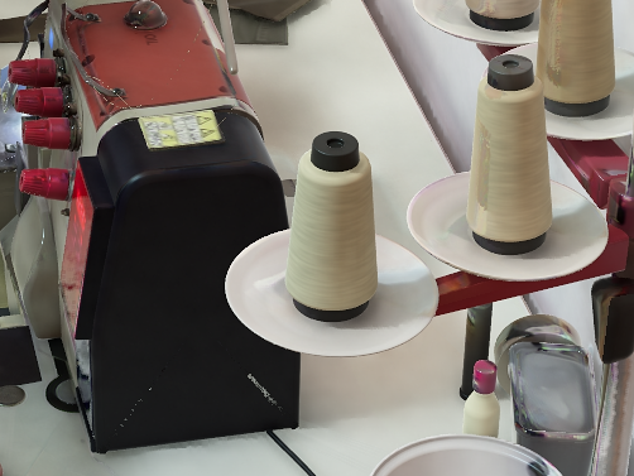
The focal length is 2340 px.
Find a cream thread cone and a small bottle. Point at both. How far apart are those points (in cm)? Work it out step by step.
Cream thread cone: pixel (513, 188), depth ≈ 144.2 cm
Small bottle: pixel (480, 414), depth ≈ 166.4 cm
Offset in the image plane ≈ 15.3 cm
Depth offset = 166.4 - 144.2 = 22.2 cm
Total distance = sqrt(offset in the image plane^2 + depth offset^2) = sqrt(15.3^2 + 22.2^2) = 27.0 cm
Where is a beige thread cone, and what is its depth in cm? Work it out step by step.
Pixel: (347, 268)
Edge pixels: (331, 131), (331, 321)
Apparent span = 321 - 131 = 190 px
Physical span ≈ 11.9 cm
Depth = focal length * physical span / apparent span = 2340 * 11.9 / 190 = 146.6 cm
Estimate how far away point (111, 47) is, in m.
1.75
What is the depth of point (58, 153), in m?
1.80
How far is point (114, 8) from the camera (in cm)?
180.2
